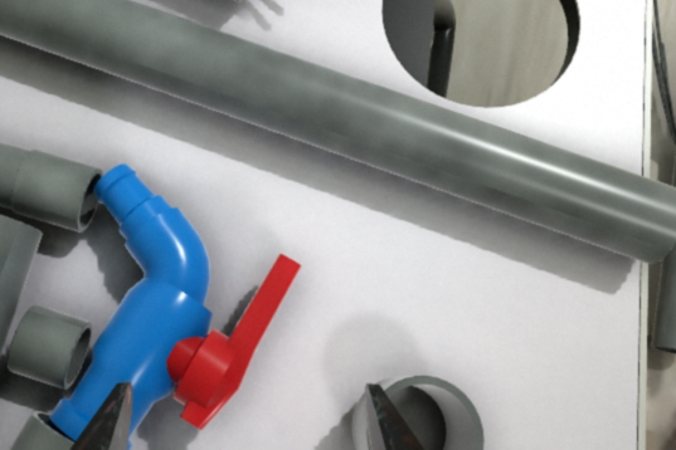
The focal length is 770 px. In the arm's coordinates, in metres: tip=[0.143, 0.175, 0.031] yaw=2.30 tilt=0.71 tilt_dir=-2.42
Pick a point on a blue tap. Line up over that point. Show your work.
Blue tap: pixel (161, 345)
Spot straight below the gripper: (248, 386)
Error right in the image ≈ -0.025 m
Error up in the image ≈ 0.012 m
Image right, in the arm's axes = (cos(yaw), sin(yaw)) = (cos(2.30), sin(2.30)) = (-0.666, 0.746)
Image up, in the arm's axes = (-sin(yaw), cos(yaw)) = (-0.746, -0.666)
Move = error right * image right + error up * image up = -0.025 * (-0.666, 0.746) + 0.012 * (-0.746, -0.666) = (0.008, -0.027) m
Target = tip + move = (0.143, 0.175) + (0.008, -0.027) = (0.151, 0.148) m
Length of the move = sqrt(0.008^2 + (-0.027)^2) = 0.028 m
Lined up to begin with (within 0.02 m)? 0.028 >= 0.02, so no
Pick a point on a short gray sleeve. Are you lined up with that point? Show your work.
Short gray sleeve: pixel (447, 394)
Spot straight below the gripper: (248, 386)
Error right in the image ≈ 0.058 m
Error up in the image ≈ -0.002 m
Image right, in the arm's axes = (cos(yaw), sin(yaw)) = (cos(2.30), sin(2.30)) = (-0.666, 0.746)
Image up, in the arm's axes = (-sin(yaw), cos(yaw)) = (-0.746, -0.666)
Move = error right * image right + error up * image up = 0.058 * (-0.666, 0.746) + (-0.002) * (-0.746, -0.666) = (-0.037, 0.045) m
Target = tip + move = (0.143, 0.175) + (-0.037, 0.045) = (0.106, 0.220) m
Length of the move = sqrt((-0.037)^2 + 0.045^2) = 0.058 m
Lined up (within 0.02 m)? 0.058 >= 0.02, so no
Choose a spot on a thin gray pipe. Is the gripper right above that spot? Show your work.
Thin gray pipe: pixel (64, 192)
Spot straight below the gripper: (248, 386)
Error right in the image ≈ -0.058 m
Error up in the image ≈ 0.060 m
Image right, in the arm's axes = (cos(yaw), sin(yaw)) = (cos(2.30), sin(2.30)) = (-0.666, 0.746)
Image up, in the arm's axes = (-sin(yaw), cos(yaw)) = (-0.746, -0.666)
Move = error right * image right + error up * image up = -0.058 * (-0.666, 0.746) + 0.060 * (-0.746, -0.666) = (-0.006, -0.083) m
Target = tip + move = (0.143, 0.175) + (-0.006, -0.083) = (0.137, 0.092) m
Length of the move = sqrt((-0.006)^2 + (-0.083)^2) = 0.083 m
Lined up (within 0.02 m)? 0.083 >= 0.02, so no
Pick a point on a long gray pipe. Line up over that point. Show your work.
Long gray pipe: pixel (636, 233)
Spot straight below the gripper: (248, 386)
Error right in the image ≈ 0.122 m
Error up in the image ≈ 0.047 m
Image right, in the arm's axes = (cos(yaw), sin(yaw)) = (cos(2.30), sin(2.30)) = (-0.666, 0.746)
Image up, in the arm's axes = (-sin(yaw), cos(yaw)) = (-0.746, -0.666)
Move = error right * image right + error up * image up = 0.122 * (-0.666, 0.746) + 0.047 * (-0.746, -0.666) = (-0.116, 0.060) m
Target = tip + move = (0.143, 0.175) + (-0.116, 0.060) = (0.027, 0.235) m
Length of the move = sqrt((-0.116)^2 + 0.060^2) = 0.131 m
Lined up to begin with (within 0.02 m)? 0.131 >= 0.02, so no
